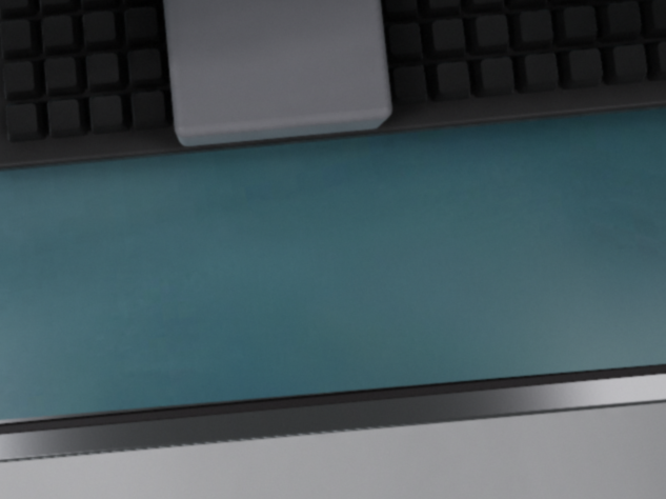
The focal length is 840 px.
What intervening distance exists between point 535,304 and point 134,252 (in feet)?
0.599

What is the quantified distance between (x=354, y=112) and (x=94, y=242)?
134 mm

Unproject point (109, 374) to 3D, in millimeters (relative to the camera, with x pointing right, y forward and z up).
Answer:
(-102, 374, -57)

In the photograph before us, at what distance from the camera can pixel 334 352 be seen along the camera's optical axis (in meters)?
0.386

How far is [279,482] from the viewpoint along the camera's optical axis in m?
1.113

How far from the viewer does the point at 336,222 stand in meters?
0.387

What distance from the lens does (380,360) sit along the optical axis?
1.275ft

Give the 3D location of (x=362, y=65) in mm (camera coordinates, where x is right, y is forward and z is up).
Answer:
(11, 337, 74)

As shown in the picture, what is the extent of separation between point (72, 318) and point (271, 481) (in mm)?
788

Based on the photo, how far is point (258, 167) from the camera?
1.257 feet

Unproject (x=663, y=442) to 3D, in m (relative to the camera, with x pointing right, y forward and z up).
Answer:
(0.415, 1.172, -0.245)

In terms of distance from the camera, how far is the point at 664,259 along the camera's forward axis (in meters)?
0.404

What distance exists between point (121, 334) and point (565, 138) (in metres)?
0.221

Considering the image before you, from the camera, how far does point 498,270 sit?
1.298ft

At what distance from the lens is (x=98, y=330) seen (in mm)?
374

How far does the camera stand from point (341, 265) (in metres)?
0.387

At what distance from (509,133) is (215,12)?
5.88 inches
